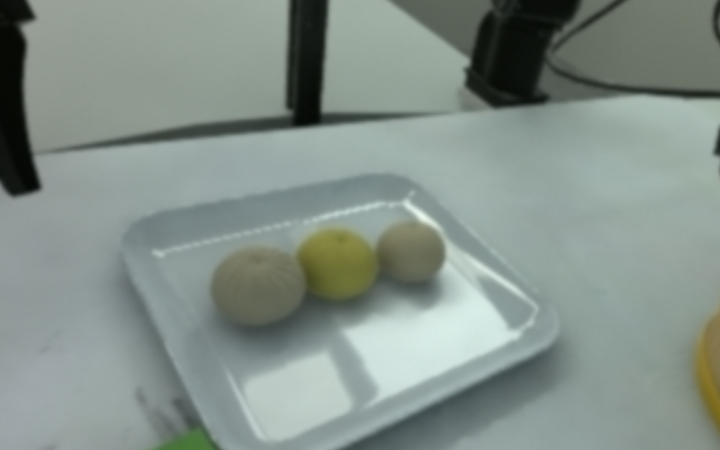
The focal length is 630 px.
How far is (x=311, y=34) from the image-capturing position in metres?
0.68

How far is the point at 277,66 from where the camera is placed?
2.736ft

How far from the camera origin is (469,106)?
0.81 metres

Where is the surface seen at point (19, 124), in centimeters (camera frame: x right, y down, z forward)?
(-14.2, -4.4, 32.2)

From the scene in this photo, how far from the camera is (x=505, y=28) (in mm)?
722

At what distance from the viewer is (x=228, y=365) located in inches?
15.18

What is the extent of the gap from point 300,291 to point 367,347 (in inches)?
2.13

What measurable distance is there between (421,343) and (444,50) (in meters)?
0.67

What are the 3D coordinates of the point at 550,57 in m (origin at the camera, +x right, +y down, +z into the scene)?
(0.102, -0.090, 0.319)

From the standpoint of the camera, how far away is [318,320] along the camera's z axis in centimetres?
41.9

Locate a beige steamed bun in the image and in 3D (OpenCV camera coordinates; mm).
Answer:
(397, 255), at (29, 20, 435)

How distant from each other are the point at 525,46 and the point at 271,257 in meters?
0.46

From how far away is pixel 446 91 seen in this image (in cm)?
84.1

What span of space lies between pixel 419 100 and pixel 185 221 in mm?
413

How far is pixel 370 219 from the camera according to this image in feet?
1.69

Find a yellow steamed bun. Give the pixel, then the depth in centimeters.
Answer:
(325, 264), 41.7 centimeters
